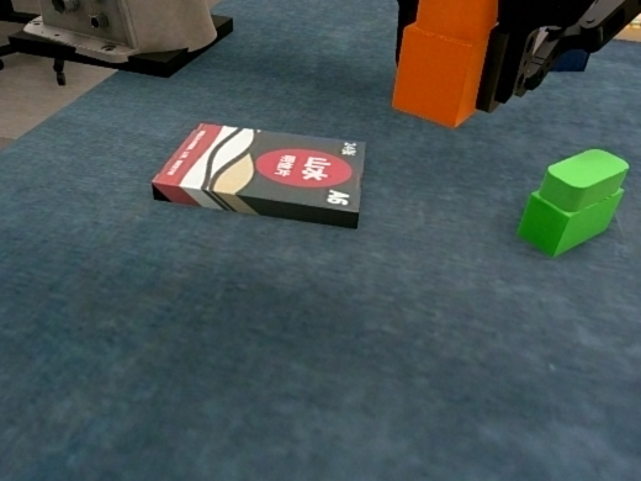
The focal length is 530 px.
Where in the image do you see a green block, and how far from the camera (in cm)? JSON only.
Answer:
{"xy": [568, 221], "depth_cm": 34.8}

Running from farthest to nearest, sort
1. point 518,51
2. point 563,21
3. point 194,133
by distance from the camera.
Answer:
1. point 194,133
2. point 518,51
3. point 563,21

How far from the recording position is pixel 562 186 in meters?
0.342

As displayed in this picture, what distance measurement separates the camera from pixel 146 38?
1.864ft

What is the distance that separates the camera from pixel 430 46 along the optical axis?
213mm

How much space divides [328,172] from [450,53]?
20.8 centimetres

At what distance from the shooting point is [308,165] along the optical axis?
1.367 ft

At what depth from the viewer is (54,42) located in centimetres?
58.8

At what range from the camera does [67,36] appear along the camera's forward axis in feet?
1.952

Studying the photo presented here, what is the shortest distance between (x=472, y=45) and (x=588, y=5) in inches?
1.59

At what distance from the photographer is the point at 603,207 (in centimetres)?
36.8

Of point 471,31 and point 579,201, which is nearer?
point 471,31

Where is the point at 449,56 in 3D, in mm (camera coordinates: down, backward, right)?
(-74, -210, 52)

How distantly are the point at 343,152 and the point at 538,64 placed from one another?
162mm

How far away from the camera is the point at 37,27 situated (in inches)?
24.17

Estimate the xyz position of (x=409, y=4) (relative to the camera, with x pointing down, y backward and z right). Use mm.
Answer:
(-101, -224, 38)

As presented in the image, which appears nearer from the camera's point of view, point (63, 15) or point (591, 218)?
point (591, 218)

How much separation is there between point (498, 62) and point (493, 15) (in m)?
0.018
